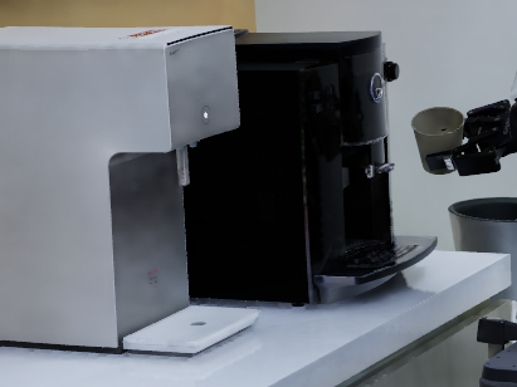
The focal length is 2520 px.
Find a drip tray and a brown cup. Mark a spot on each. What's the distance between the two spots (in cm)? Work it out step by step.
Drip tray: pixel (210, 342), depth ≈ 310.7 cm
Brown cup: pixel (427, 145), depth ≈ 329.1 cm
Difference across the image ≈ 37.0 cm
Depth difference = 329.1 − 310.7 = 18.4 cm
Distance = √(difference across the image² + depth difference²) = √(37.0² + 18.4²) = 41.3 cm
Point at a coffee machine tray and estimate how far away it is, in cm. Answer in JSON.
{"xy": [349, 275], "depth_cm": 329.9}
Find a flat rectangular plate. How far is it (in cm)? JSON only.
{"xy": [199, 321], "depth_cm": 317.8}
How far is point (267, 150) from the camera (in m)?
3.293
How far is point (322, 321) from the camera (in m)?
3.255
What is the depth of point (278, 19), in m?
4.166
